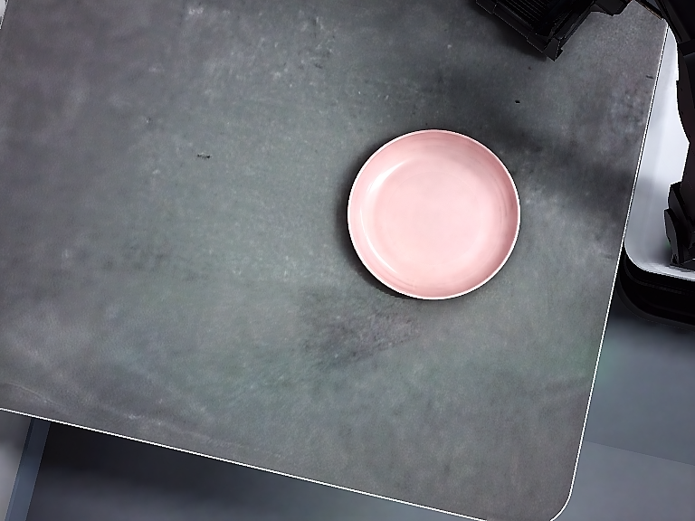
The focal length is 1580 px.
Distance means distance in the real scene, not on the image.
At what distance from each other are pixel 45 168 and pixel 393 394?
0.486 metres

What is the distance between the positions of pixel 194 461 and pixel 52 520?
245 mm

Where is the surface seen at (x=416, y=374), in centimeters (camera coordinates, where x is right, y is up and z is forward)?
(7.9, -13.0, 179.4)

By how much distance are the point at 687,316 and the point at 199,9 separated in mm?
972

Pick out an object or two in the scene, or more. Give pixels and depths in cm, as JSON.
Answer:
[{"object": "pink plate", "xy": [442, 206], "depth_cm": 182.2}]

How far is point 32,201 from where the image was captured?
184.5 centimetres

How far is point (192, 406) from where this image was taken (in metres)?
1.797

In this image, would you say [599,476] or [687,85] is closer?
[687,85]

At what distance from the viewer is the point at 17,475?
243.8 centimetres

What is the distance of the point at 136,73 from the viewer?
1865 millimetres

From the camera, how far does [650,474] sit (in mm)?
2512

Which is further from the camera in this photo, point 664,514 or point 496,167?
point 664,514

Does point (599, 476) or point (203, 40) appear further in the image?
point (599, 476)

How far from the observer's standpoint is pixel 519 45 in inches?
72.99

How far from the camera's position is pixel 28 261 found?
1833 millimetres

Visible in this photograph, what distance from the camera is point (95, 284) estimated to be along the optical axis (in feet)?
5.989

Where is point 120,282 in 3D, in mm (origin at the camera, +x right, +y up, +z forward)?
(-263, -26, 1825)

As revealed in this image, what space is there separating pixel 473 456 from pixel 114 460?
36.77 inches
